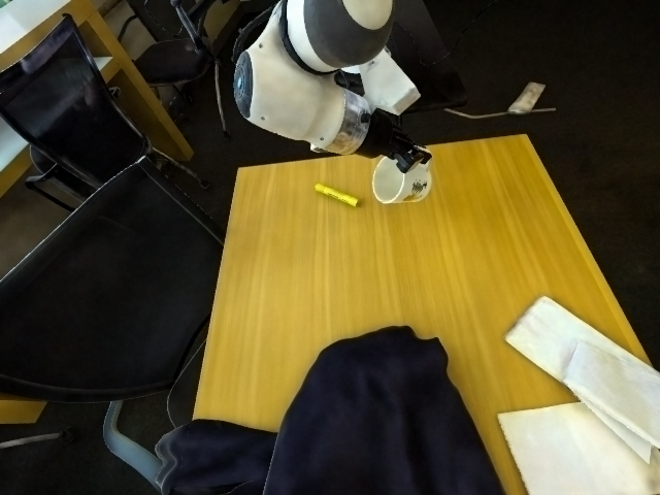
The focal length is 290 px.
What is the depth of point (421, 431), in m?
0.419
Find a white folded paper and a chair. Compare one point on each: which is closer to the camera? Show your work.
White folded paper: pixel (549, 343), depth ≈ 48.8 cm
Chair: pixel (71, 134), depth ≈ 109.3 cm
Comparison: 48.8 < 109.3
Closer to the camera: white folded paper
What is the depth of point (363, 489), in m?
0.385
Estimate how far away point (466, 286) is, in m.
0.566
